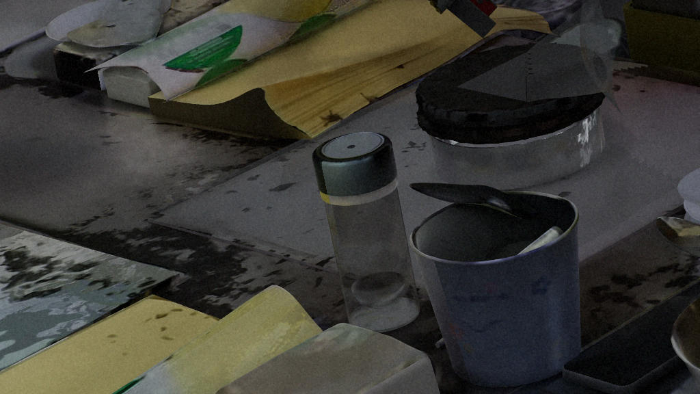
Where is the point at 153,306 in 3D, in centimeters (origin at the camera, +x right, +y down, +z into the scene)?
(-19.8, 11.0, 266.4)

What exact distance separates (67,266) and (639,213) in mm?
611

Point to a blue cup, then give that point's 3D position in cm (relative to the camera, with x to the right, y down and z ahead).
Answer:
(513, 314), at (14.6, 10.5, 235.4)

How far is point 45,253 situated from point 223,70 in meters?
0.469

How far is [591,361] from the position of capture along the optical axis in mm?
2341

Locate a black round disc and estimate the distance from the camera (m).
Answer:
[464,106], 2.804 m

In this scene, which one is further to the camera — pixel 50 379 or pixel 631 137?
pixel 631 137

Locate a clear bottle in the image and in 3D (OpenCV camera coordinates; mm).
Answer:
[379,261], at (28, 61, 2515)

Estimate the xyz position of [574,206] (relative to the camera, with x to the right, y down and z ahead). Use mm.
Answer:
(204, 9, 2401)

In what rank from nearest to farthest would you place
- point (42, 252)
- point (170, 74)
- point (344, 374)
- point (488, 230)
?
point (344, 374), point (488, 230), point (42, 252), point (170, 74)

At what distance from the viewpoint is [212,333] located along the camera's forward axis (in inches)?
97.71

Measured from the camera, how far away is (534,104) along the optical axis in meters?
2.772

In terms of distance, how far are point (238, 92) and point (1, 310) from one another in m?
0.535

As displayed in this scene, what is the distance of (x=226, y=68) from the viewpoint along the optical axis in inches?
127.49

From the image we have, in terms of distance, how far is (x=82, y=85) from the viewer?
3.356 meters

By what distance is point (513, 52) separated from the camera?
2.932 m

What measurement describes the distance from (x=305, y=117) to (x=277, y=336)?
62.0 cm

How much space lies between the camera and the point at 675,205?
268.5 cm

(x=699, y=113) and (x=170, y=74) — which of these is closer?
(x=699, y=113)

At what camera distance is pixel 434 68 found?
3.174 metres
